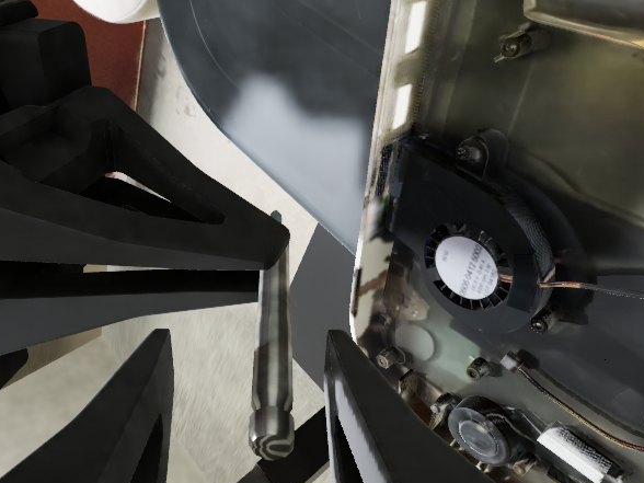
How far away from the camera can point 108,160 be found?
0.528 ft

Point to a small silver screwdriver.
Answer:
[277,382]

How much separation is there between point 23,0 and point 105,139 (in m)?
0.046

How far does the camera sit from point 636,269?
168mm

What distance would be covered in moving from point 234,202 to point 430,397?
12.8cm

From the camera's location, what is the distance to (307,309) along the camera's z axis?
1111 mm

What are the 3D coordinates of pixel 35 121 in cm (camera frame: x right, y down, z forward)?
(-7.4, -3.1, 14.3)

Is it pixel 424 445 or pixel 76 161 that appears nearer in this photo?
pixel 424 445

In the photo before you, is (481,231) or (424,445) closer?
(424,445)

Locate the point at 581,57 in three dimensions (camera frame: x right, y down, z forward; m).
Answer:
(0.063, -0.046, 0.153)

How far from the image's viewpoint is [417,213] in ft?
0.634

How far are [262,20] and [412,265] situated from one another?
4.30 inches

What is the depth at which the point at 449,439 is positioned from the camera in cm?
23.2

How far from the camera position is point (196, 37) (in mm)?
254

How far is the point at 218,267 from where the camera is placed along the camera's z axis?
0.433 feet

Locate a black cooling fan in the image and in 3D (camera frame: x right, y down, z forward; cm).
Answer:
(502, 283), at (5.2, 1.2, 18.6)

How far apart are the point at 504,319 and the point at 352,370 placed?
0.106 metres

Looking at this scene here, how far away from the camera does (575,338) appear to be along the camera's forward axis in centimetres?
18.9

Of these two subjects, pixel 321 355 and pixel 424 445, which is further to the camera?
pixel 321 355
